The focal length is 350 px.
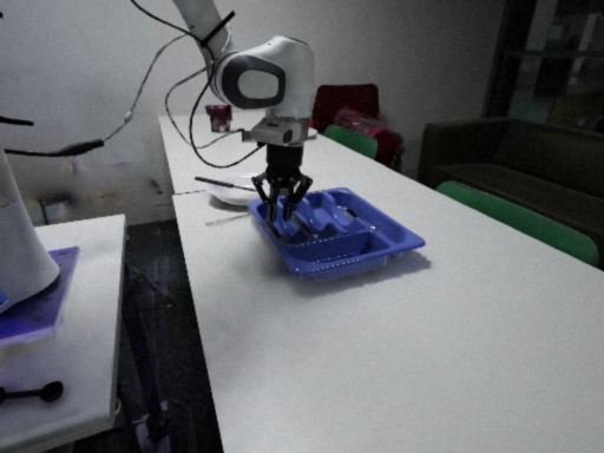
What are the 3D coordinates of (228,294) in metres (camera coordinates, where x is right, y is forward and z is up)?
(-0.130, 0.624, -0.119)

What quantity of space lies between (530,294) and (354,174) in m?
0.71

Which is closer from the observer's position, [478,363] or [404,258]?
[478,363]

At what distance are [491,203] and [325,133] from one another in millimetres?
1101

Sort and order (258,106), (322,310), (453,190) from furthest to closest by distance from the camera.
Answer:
(453,190), (258,106), (322,310)

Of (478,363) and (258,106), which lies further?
(258,106)

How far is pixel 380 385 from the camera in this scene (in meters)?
0.45

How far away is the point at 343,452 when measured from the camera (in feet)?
1.24

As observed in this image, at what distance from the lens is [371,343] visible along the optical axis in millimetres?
518

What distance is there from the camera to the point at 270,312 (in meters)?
0.58

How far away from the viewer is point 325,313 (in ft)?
1.90

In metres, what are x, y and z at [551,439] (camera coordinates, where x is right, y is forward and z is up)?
(0.275, 0.390, -0.234)

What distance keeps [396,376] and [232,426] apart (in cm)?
21.5

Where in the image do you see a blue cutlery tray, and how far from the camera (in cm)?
(341, 251), 72.6 cm

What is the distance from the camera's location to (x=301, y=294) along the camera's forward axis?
0.62 m

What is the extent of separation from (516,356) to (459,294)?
5.64 inches

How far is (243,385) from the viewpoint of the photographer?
1.493 ft

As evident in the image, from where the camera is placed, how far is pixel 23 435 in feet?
1.23
